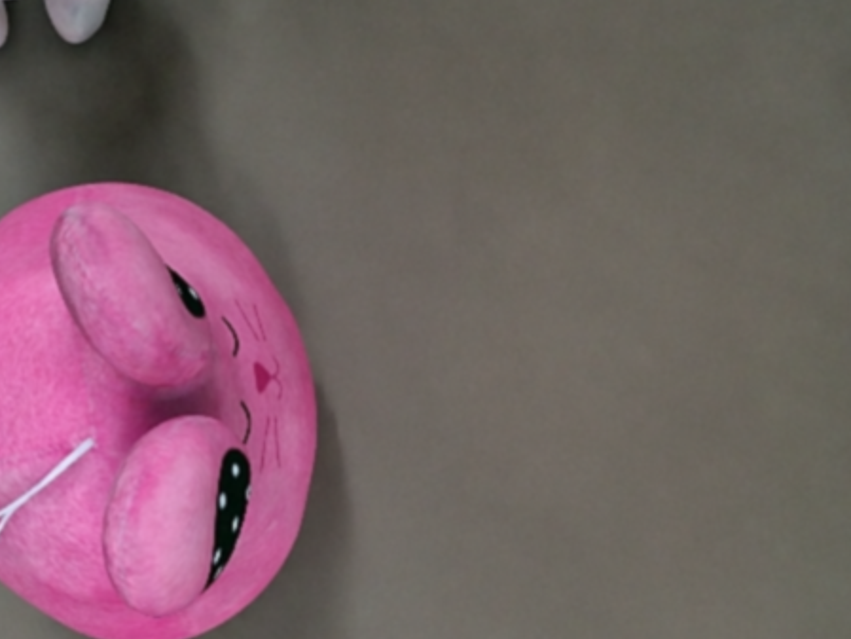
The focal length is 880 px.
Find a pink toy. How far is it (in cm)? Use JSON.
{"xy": [150, 505], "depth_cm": 24.7}
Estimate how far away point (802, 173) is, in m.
0.521
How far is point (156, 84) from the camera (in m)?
0.465
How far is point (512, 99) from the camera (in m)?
0.498
